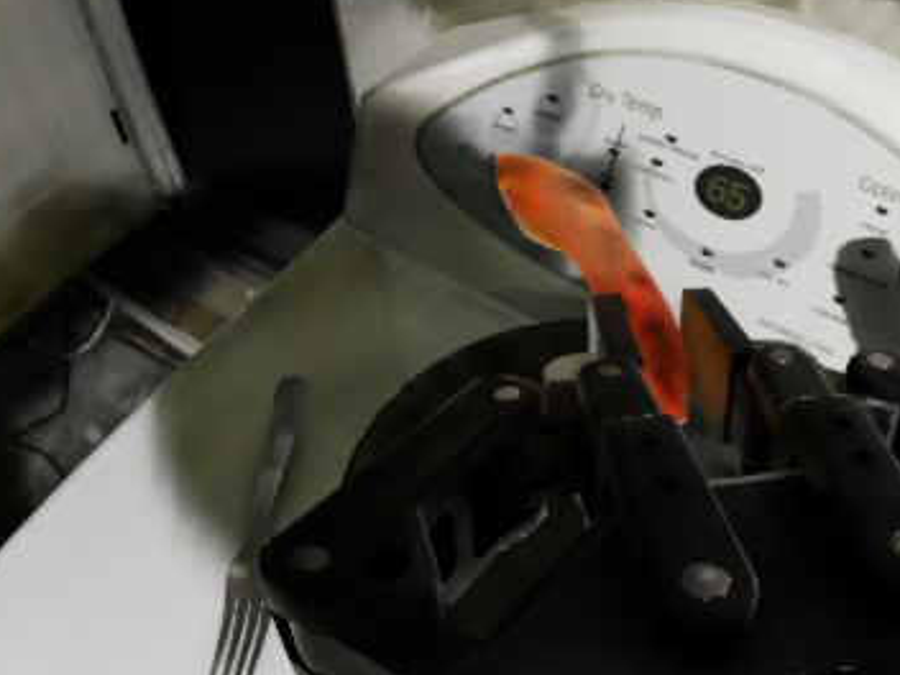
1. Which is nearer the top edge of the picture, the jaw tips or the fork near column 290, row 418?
The jaw tips
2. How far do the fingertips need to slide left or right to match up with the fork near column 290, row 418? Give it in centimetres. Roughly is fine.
Left 15 cm
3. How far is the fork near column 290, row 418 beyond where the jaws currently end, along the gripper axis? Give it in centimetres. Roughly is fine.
Around 15 cm
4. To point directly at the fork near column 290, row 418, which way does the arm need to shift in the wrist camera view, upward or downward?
Down
